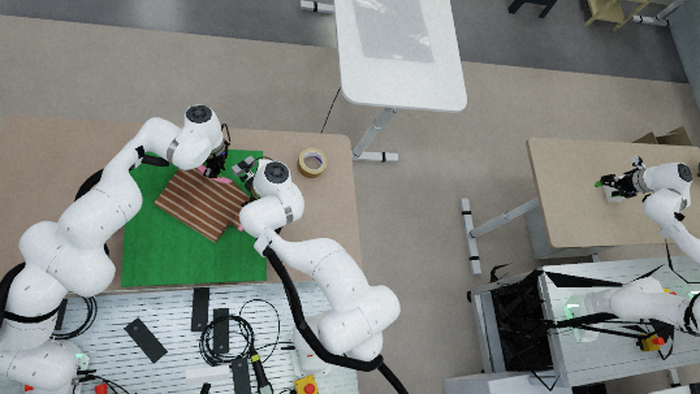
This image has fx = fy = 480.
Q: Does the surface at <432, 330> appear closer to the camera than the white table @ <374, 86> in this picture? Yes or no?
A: No
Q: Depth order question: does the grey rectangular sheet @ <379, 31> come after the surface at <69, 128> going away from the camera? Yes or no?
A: Yes
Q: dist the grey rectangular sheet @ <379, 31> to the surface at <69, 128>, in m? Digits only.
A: 1.36
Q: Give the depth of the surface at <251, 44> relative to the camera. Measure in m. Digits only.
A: 3.08
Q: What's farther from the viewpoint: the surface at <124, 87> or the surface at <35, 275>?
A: surface at <124, 87>
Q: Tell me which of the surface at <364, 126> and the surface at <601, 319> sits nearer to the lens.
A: surface at <601, 319>
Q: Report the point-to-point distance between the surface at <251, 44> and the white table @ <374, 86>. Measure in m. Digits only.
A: 1.24
